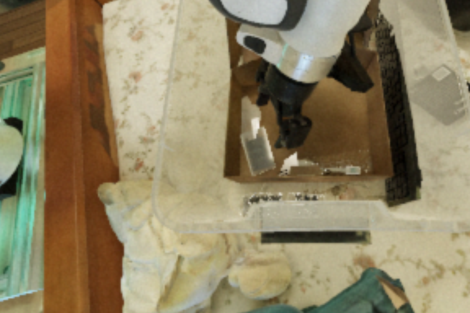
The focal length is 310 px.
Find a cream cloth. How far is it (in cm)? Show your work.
Position in the image: (191, 274)
Endpoints: (124, 274), (282, 251)
Span in pixels = sqrt((282 - 124)**2 + (274 - 251)**2) = 160 px
Real span ~ 26.4 cm
Distance = focal length * real span / span in pixels = 310 * 26.4 / 160 = 51.1 cm
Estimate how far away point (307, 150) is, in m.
0.626
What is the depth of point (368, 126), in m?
0.629
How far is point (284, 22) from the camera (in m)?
0.313
